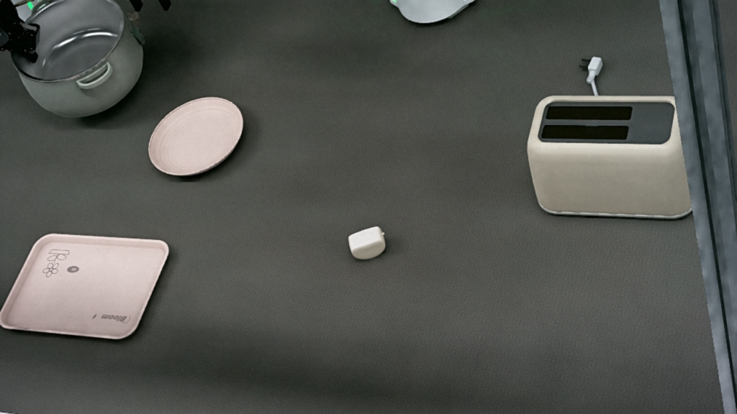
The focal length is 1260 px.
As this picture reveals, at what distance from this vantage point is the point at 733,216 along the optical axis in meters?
1.21

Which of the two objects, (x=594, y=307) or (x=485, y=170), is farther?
(x=485, y=170)

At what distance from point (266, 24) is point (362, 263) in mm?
715

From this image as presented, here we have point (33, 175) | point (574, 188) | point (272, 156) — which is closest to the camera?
point (574, 188)

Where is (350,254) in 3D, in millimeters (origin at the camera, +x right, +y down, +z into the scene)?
(-31, 85, 2232)

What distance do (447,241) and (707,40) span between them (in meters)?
1.18

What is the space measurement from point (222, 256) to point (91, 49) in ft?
2.09

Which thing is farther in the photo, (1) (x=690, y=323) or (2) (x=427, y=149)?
(2) (x=427, y=149)

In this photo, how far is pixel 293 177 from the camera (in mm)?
2390

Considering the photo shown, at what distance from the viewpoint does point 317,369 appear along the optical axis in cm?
210.2

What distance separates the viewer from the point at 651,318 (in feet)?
6.48

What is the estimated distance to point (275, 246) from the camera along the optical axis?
2297mm

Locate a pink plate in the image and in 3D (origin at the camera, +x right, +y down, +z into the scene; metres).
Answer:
[209,141], at (-0.318, -0.130, 2.507)

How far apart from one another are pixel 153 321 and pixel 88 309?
0.478ft

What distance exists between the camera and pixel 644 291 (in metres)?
2.01

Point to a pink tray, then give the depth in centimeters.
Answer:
(62,270), 241.2 centimeters

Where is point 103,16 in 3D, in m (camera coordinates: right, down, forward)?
(-0.561, -0.404, 2.658)

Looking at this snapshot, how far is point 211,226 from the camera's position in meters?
2.37

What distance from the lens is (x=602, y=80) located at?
7.579 feet

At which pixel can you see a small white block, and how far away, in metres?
(369,241), 2.186 metres
